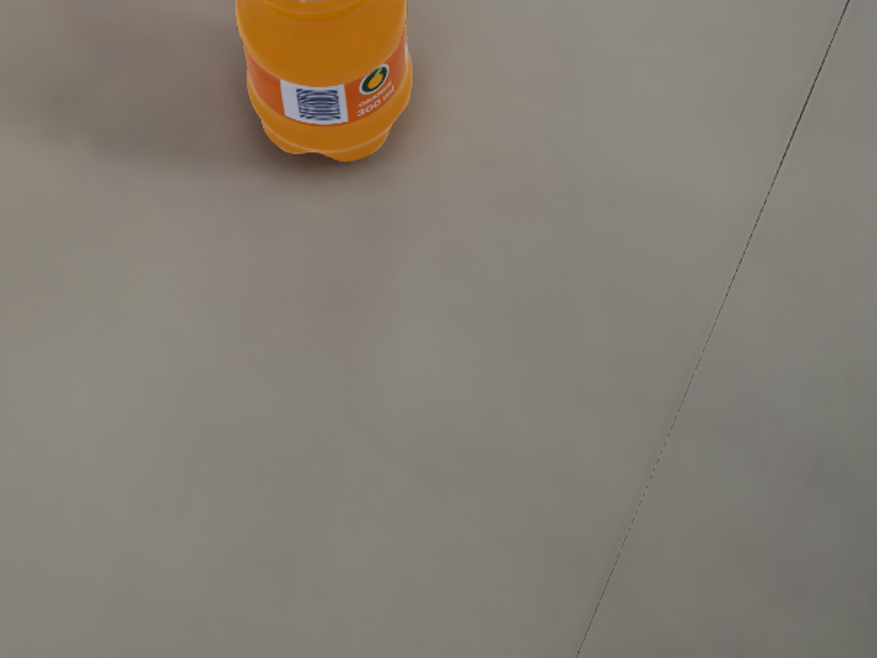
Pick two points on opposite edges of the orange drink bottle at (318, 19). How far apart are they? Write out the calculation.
True size ≈ 6.0 cm
Edge pixels: (236, 28), (407, 10)
Size in the image = √((407 − 236)² + (28 − 10)²) = 172 px
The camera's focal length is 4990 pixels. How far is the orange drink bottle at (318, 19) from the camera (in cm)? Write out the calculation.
Distance from the camera = focal length × true size ÷ size in the image = 4990 × 6.0 ÷ 172 = 174.1 cm
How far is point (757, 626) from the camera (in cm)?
169.8
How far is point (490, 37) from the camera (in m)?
1.831
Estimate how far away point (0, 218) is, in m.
1.817
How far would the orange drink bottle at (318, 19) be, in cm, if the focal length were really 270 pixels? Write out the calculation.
Distance from the camera = focal length × true size ÷ size in the image = 270 × 6.0 ÷ 172 = 9.4 cm
